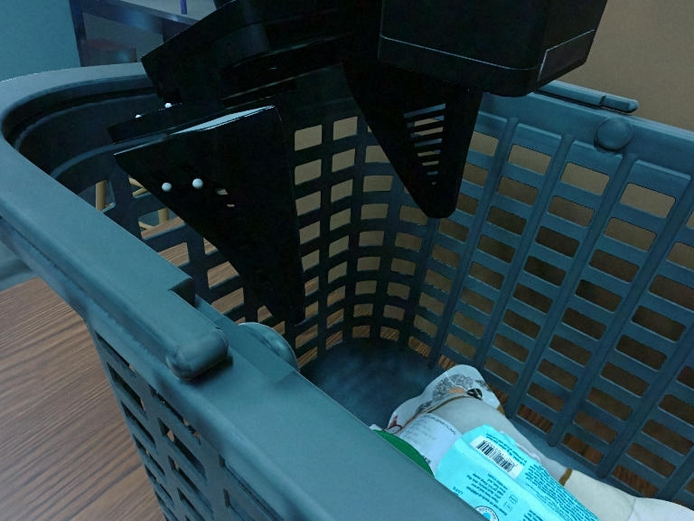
Operator: Work out how far the grey plastic basket at column 248, row 379 is from the camera's viewpoint.
(a) 8 cm
(b) 12 cm
(c) 6 cm
Robot: a
Operator: Where along the depth axis is the surface at column 576, row 105, counting from the camera?
(a) 3 cm
(b) 14 cm
(c) 6 cm
(d) 29 cm
Robot: d
Operator: Does the gap between the lens and the surface at column 382, row 235 exceed 100 cm?
(a) No
(b) Yes
Robot: a
Operator: Is it the case that the surface at column 160, row 127 is closer to the camera than the surface at column 323, row 285?
(a) Yes
(b) No
Robot: a
